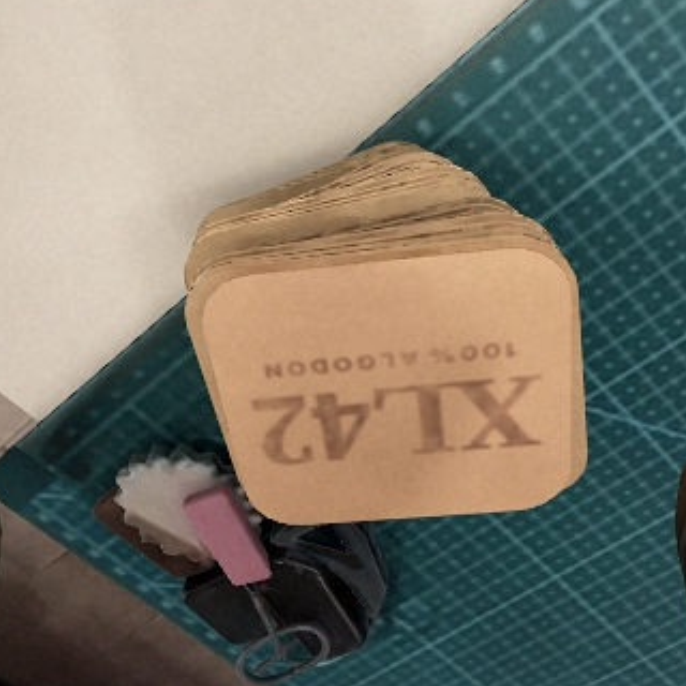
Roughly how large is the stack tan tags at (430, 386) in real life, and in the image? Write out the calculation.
Real span ≈ 5.9 cm
Endpoints: (223, 408), (570, 372)
Span in the image = sqrt((570 - 223)^2 + (408 - 372)^2) = 349 px
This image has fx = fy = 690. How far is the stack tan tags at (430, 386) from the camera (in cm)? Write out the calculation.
Distance = focal length * real span / span in the image = 690 * 5.9 / 349 = 11.7 cm
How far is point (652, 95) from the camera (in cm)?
14.9
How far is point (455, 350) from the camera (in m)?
0.11
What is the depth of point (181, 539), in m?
0.20
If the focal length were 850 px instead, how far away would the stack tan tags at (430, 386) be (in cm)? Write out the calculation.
Distance = focal length * real span / span in the image = 850 * 5.9 / 349 = 14.4 cm
